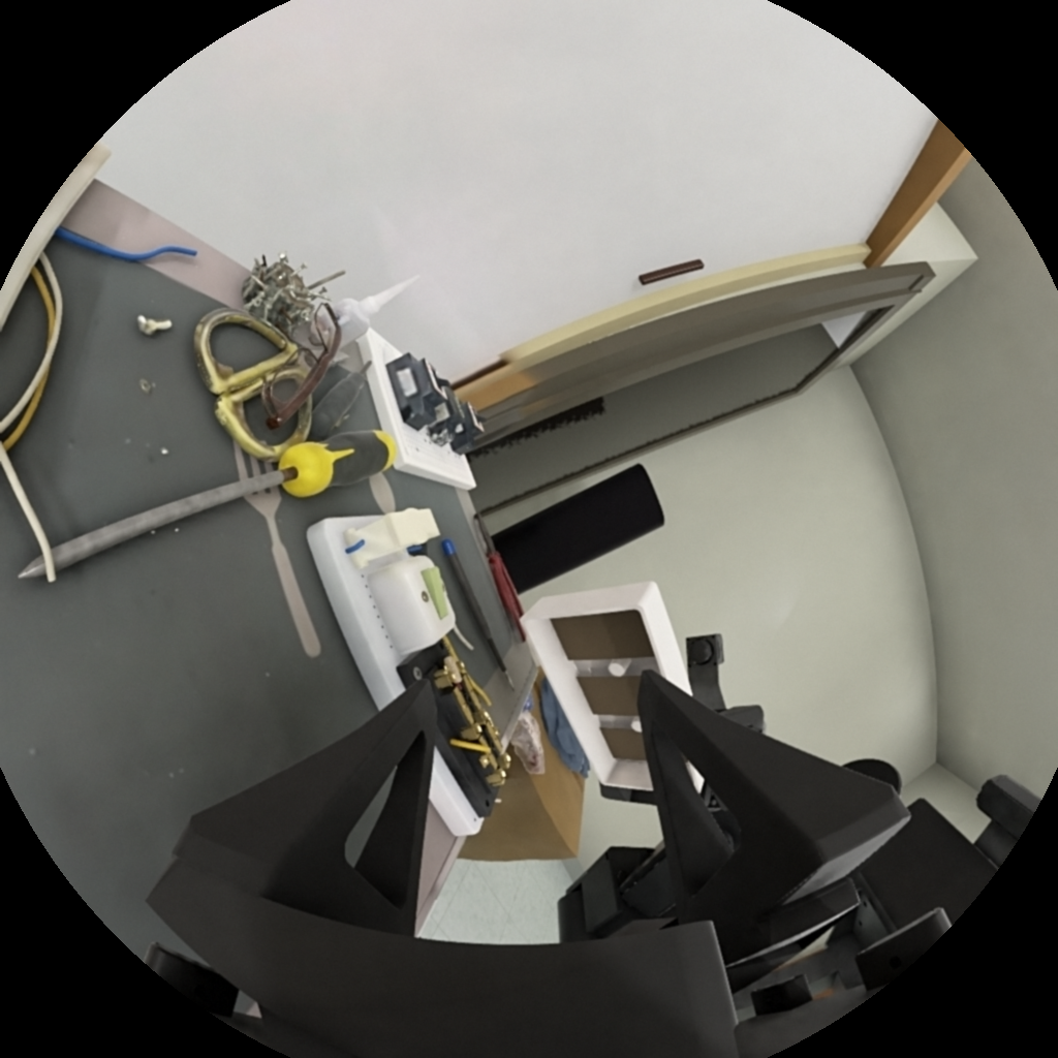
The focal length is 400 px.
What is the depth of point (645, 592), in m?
0.146
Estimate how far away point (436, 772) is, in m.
0.213
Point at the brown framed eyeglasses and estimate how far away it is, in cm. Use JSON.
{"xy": [301, 383], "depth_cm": 21.2}
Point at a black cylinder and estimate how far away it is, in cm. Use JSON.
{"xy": [576, 524], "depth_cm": 109.4}
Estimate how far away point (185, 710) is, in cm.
9.9
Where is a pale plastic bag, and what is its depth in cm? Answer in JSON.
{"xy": [526, 748], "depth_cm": 79.9}
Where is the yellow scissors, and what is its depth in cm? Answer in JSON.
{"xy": [238, 427], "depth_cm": 16.9}
